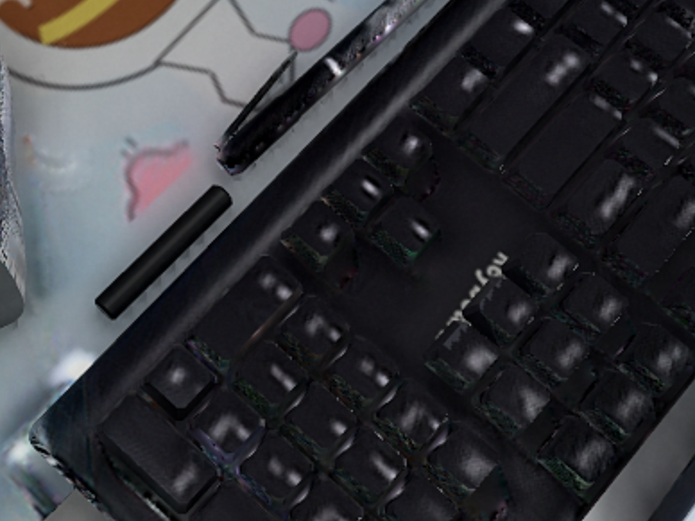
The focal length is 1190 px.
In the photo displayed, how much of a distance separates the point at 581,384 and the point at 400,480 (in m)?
0.062

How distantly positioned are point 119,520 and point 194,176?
109mm

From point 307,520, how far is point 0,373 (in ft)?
0.337

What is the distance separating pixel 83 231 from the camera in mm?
369

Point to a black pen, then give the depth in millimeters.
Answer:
[321,79], 382 millimeters

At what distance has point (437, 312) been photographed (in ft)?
1.194

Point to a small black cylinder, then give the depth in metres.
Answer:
(169, 255), 0.362 metres

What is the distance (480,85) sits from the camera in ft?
1.239

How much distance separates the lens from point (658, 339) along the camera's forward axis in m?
0.355

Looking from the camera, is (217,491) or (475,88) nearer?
(217,491)

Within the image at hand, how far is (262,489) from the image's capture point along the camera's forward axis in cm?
33.7

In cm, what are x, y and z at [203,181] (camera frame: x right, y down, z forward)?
(-4.6, -2.5, 37.8)

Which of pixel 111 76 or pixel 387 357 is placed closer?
pixel 387 357

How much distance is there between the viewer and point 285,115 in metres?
0.377

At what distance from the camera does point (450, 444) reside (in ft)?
1.121

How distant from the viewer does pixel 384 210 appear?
373mm

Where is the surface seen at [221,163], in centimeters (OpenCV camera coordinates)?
(-4.0, -3.1, 37.5)

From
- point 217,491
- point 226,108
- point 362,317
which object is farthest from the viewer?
point 226,108
